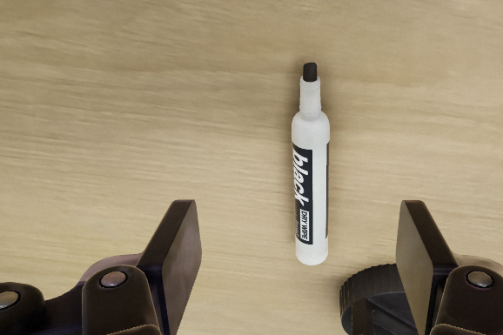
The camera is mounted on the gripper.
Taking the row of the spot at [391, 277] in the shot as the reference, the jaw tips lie above it.
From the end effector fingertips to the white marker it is 6.2 cm.
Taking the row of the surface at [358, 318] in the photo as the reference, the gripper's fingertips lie above it.
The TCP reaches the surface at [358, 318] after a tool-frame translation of 3.4 cm to the right, 10.7 cm down and 8.3 cm forward.
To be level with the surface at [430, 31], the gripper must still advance 5.7 cm.
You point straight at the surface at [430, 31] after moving 5.1 cm to the right and 5.3 cm up.
